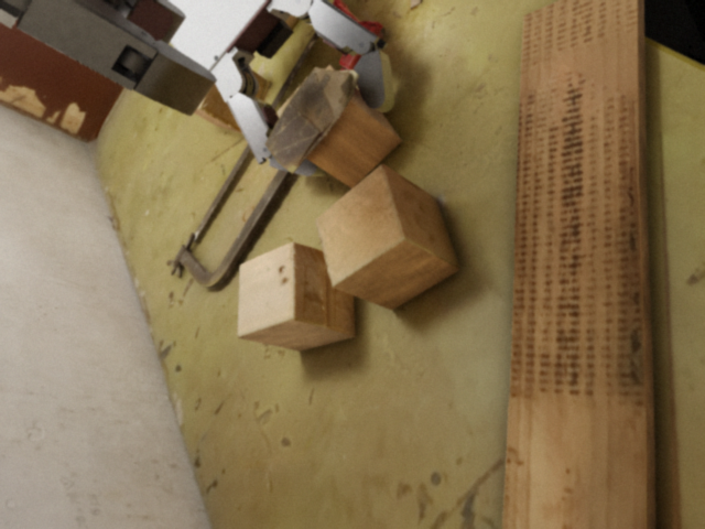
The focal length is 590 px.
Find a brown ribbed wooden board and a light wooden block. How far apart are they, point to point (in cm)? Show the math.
Brown ribbed wooden board: pixel (570, 347), depth ≈ 39.6 cm
Light wooden block: pixel (357, 235), depth ≈ 47.6 cm
Difference across the image ≈ 16.4 cm
Depth difference = 47.6 − 39.6 = 8.0 cm
Straight-line distance = √(difference across the image² + depth difference²) = √(16.4² + 8.0²) = 18.2 cm
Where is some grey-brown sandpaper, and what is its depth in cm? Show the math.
Location: (311, 116)
Opposite edges: (276, 160), (343, 70)
Size in pixels = √((343 − 276)² + (160 − 70)²) = 112 px
True size ≈ 10.8 cm
Depth = focal length × true size / size in pixels = 590 × 10.8 / 112 = 56.9 cm
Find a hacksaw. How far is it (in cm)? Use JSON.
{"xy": [279, 181], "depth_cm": 68.1}
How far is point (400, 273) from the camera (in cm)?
48.0
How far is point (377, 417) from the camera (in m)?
0.507
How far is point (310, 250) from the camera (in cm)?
54.0
